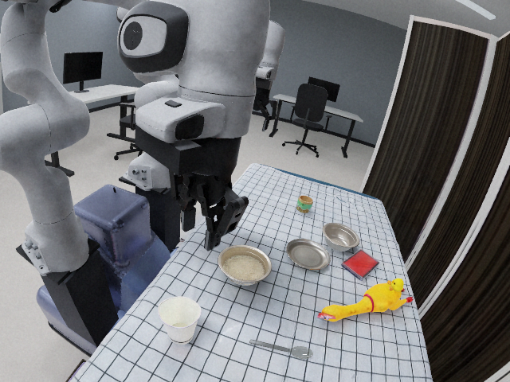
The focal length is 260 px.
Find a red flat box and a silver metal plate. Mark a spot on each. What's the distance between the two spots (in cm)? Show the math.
Red flat box: pixel (362, 270), depth ≈ 71.1 cm
Silver metal plate: pixel (310, 259), depth ≈ 74.1 cm
Difference across the image ≈ 16.2 cm
Depth difference = 74.1 - 71.1 = 3.0 cm
Total distance = sqrt(difference across the image^2 + depth difference^2) = sqrt(16.2^2 + 3.0^2) = 16.5 cm
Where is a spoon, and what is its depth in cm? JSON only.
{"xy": [305, 350], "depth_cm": 46.4}
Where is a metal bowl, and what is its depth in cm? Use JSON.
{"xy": [254, 251], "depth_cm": 67.3}
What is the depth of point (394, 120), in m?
1.26
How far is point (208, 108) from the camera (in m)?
0.23
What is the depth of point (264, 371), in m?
0.41
